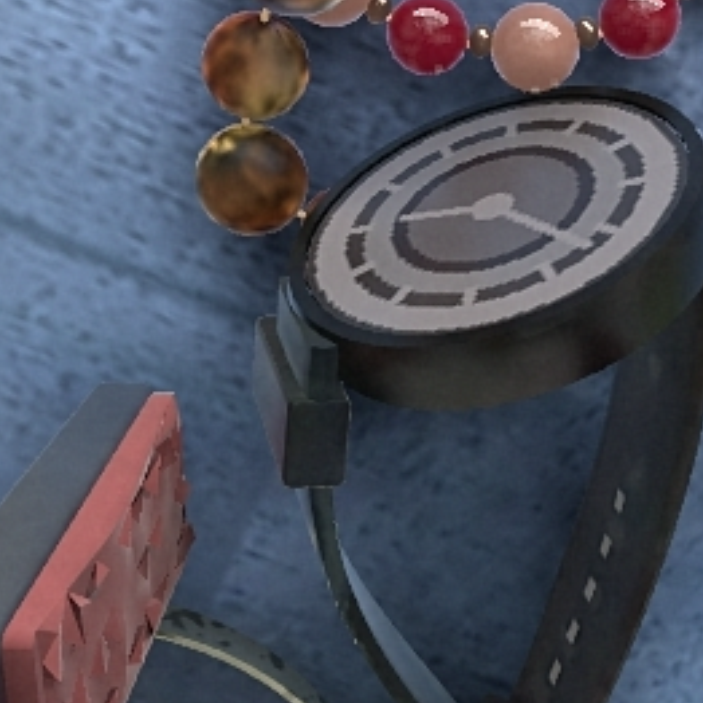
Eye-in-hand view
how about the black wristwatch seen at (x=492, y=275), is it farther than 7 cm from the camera yes
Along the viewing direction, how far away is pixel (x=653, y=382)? 12.2 cm
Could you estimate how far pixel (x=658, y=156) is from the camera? 10.7 cm
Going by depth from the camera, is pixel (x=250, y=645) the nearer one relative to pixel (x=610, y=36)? no
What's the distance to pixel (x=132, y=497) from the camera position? 10.5 cm
